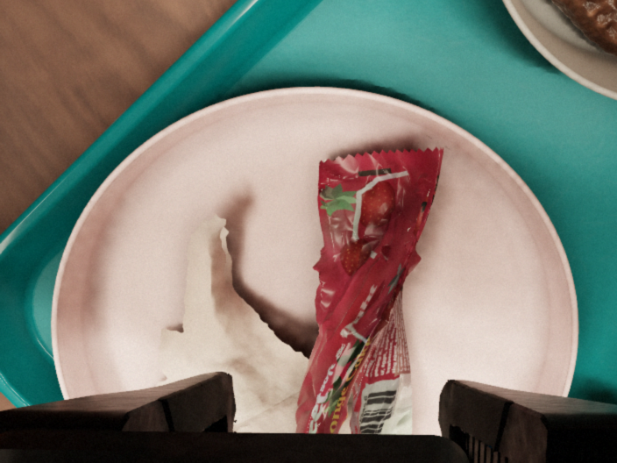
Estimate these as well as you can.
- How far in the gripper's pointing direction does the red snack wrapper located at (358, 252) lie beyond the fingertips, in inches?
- 2.5 inches
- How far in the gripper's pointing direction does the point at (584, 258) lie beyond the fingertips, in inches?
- 3.3 inches
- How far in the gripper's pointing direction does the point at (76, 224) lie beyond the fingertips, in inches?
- 2.3 inches
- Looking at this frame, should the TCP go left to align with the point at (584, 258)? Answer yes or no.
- no
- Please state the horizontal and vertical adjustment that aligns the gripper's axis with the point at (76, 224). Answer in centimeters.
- 8.6 centimeters to the left / 3.3 centimeters up
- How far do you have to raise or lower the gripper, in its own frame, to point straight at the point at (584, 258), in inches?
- 0.6 inches up
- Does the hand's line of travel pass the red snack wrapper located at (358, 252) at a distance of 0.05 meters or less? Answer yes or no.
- yes
